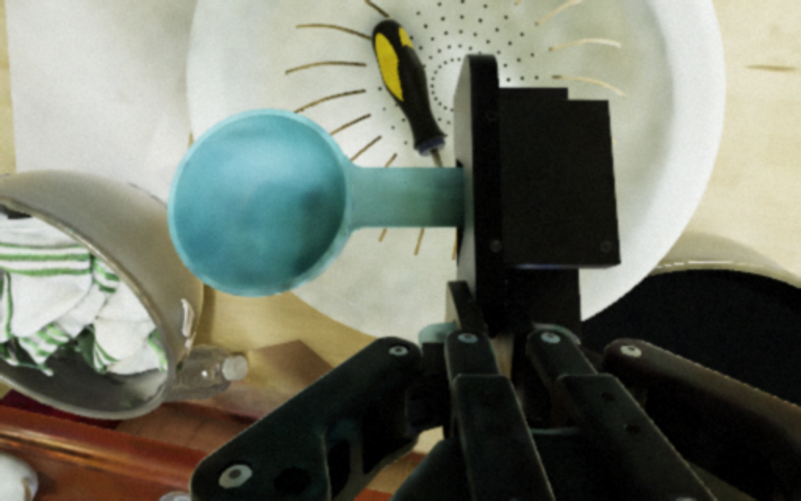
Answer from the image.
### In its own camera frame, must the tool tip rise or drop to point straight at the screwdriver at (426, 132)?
In the picture, up.

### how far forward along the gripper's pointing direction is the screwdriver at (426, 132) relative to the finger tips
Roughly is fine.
17 centimeters more.

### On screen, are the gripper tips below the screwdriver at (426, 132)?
Yes.

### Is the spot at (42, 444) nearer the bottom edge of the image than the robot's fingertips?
Yes.

